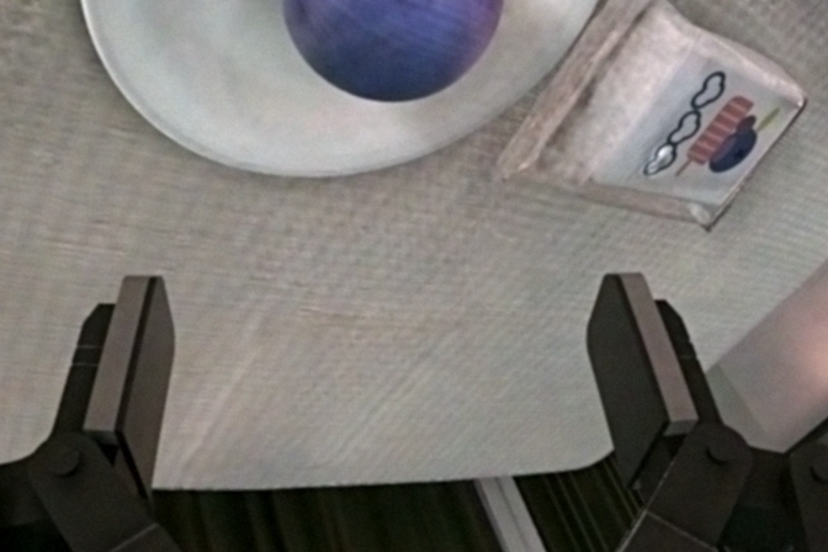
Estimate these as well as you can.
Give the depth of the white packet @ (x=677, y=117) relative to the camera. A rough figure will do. 29 cm
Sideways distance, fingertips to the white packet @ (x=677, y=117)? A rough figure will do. 13 cm to the right
